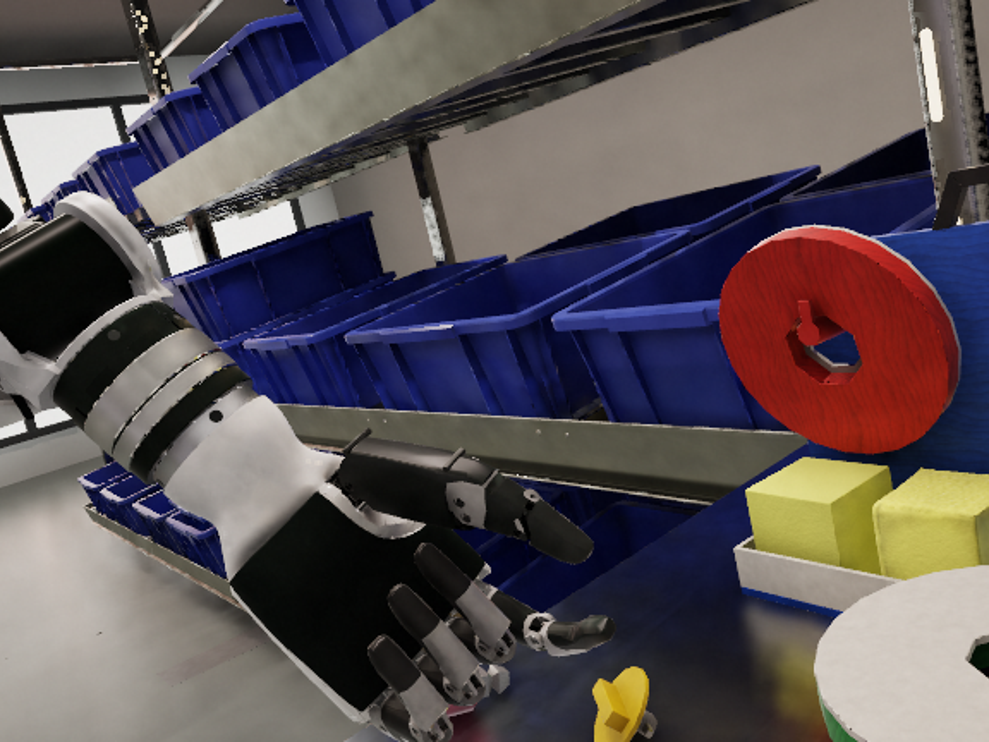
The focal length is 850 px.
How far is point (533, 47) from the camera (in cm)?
96.7
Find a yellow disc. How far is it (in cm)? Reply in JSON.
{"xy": [617, 718], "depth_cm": 38.0}
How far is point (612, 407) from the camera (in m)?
1.002
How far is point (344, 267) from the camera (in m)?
2.038
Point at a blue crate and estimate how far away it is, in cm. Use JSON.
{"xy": [272, 267], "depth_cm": 191.7}
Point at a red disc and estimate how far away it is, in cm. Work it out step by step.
Location: (854, 416)
Edges: (751, 249), (929, 427)
Size in pixels = √((929 - 751)² + (427 - 249)²) = 252 px
True size ≈ 13.7 cm
Depth = focal length × true size / size in pixels = 850 × 13.7 / 252 = 46.2 cm
